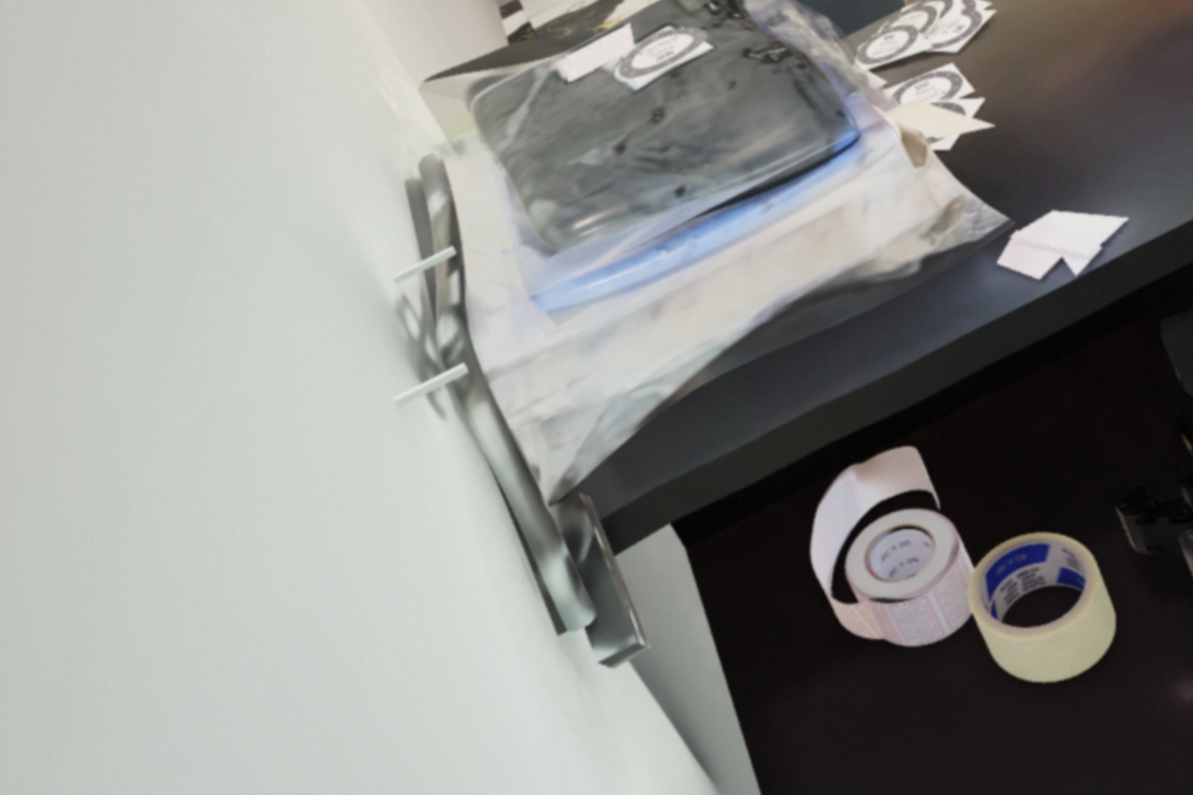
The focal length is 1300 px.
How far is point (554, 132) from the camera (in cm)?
74.9
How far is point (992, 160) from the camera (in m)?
0.788
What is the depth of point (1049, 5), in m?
0.922
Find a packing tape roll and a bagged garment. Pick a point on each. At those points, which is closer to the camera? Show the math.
Packing tape roll: at (1052, 658), depth ≈ 86.7 cm
Bagged garment: at (743, 116), depth ≈ 69.1 cm
Compare the depths: 69.1 < 86.7
Closer: bagged garment
